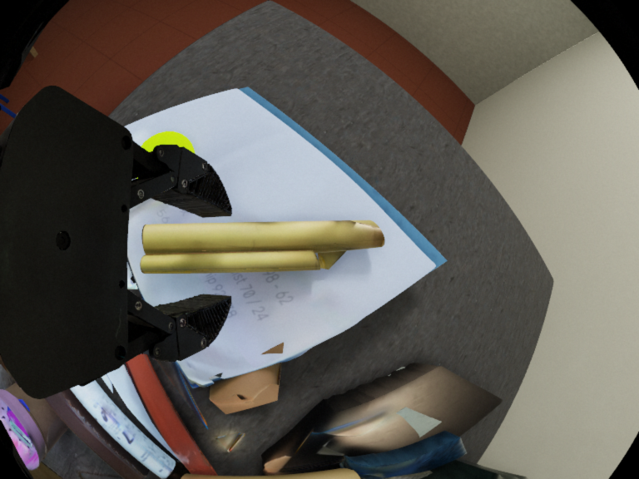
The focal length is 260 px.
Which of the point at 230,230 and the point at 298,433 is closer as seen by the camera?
the point at 230,230

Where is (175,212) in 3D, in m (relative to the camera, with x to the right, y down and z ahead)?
(-0.147, -0.028, 0.238)

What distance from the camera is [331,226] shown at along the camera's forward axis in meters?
0.228

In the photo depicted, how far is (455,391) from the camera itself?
0.306 m

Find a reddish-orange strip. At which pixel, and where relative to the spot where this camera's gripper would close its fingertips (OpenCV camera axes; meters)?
(160,418), offset (-0.111, 0.200, 0.026)

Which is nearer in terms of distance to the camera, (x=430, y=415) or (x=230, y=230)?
(x=230, y=230)

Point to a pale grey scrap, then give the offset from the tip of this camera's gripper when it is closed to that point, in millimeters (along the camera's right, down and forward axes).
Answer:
(425, 424), offset (228, 251, 94)

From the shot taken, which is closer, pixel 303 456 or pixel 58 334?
pixel 58 334

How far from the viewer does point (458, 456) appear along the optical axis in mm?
274

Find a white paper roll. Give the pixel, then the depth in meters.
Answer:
(154,460), 0.188 meters

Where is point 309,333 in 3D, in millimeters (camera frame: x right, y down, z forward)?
(-10, 89, 235)

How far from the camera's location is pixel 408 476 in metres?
0.243

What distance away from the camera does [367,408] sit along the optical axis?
256 millimetres

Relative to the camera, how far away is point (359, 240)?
9.16 inches

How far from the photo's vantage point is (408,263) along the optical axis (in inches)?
11.03

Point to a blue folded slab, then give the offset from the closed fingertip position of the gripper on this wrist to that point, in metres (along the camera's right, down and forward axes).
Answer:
[386,465], offset (0.164, 0.278, 0.048)

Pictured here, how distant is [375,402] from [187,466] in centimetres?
25.5

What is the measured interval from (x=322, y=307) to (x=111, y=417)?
0.960 feet

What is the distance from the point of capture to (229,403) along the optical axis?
0.248 metres

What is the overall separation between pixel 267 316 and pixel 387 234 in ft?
0.504

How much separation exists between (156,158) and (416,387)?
0.353 meters

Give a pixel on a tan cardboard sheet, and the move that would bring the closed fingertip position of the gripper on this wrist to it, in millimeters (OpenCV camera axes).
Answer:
[238, 387], offset (-10, 148, 51)
